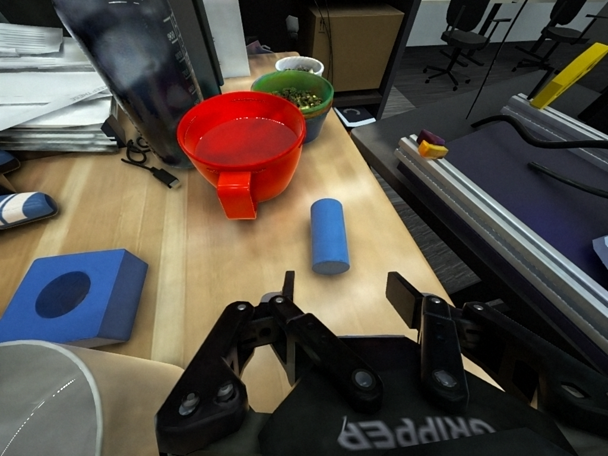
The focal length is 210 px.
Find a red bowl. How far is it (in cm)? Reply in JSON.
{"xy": [269, 144], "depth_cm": 26.6}
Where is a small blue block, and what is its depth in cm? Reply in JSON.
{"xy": [328, 223], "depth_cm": 21.7}
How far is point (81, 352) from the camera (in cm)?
8.8
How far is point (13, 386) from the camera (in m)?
0.105
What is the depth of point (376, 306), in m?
0.211
